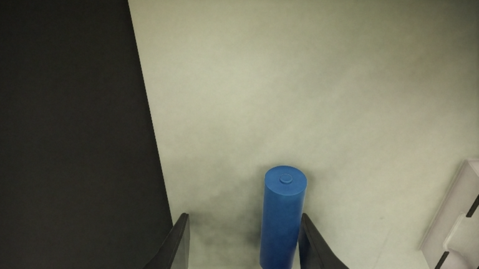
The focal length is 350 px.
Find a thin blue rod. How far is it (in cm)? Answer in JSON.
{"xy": [288, 217], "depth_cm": 12.5}
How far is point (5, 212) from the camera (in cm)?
16.0
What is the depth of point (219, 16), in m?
0.096
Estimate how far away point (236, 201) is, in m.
0.142
